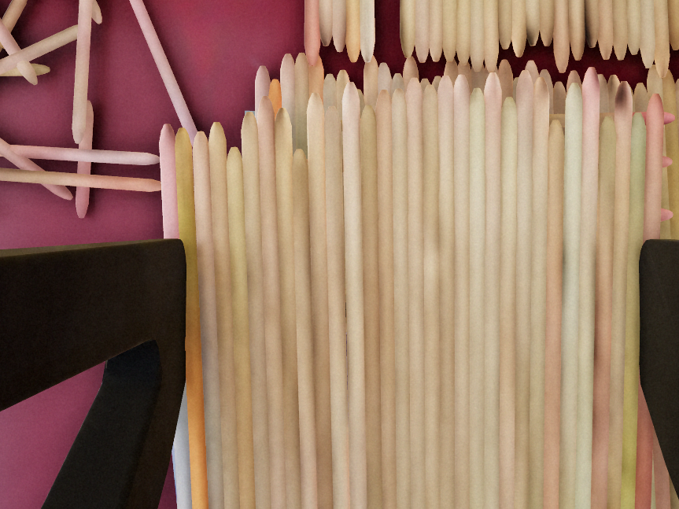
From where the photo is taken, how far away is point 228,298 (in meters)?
0.093

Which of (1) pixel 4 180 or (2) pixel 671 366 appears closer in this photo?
(2) pixel 671 366

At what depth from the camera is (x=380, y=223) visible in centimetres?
9.3

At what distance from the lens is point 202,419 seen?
0.093 m

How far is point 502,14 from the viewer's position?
102 mm

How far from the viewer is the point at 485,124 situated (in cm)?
9.3

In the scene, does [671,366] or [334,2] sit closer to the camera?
[671,366]

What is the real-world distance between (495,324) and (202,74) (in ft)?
0.173

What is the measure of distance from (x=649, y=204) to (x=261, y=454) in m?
0.055

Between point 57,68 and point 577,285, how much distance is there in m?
0.076

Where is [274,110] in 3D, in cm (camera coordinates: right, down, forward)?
(-0.9, -1.9, 10.4)

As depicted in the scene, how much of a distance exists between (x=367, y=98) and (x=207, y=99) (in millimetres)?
22

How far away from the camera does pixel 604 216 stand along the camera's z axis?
0.092 metres

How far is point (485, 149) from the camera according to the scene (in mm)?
93

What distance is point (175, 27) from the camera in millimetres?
108

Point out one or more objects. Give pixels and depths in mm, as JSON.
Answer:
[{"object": "stick panel", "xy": [473, 396], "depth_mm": 91}, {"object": "thin wooden stick", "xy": [131, 182], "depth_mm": 103}]

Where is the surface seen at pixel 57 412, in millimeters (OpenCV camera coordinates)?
(-38, 21, 106)
